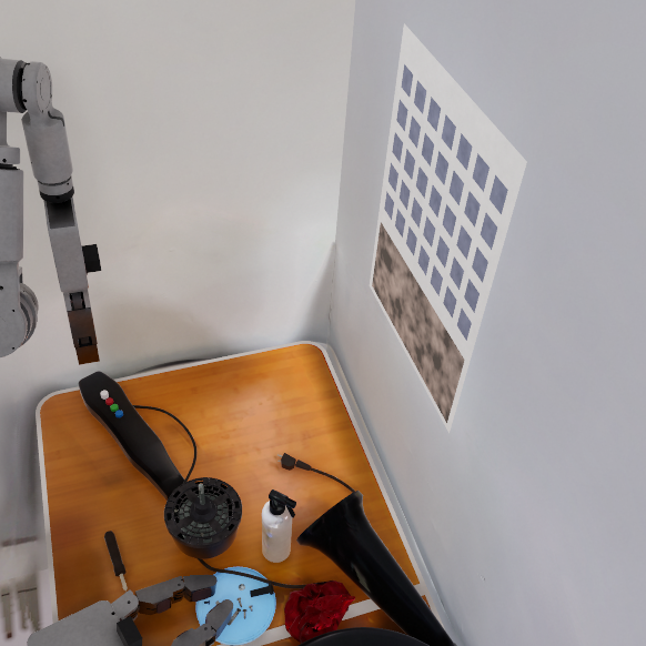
Seen from the camera, the black fan motor assembly @ (204, 526) lies at a depth of 1.26 meters.
The camera's distance to the black cone @ (406, 605) comes out to 1.20 meters.
The estimated depth of the red cloth @ (323, 601) from the camera is 1.20 meters.
Going straight from the black fan motor assembly @ (204, 526) to the white spray bottle @ (275, 552) covers 0.13 meters.
From where the picture was taken, the white spray bottle @ (275, 552) is about 1.28 meters away.
The spot at pixel (73, 629) sits 1.13 meters from the camera.
Looking through the camera, the spot at pixel (16, 66) is about 0.96 meters away.
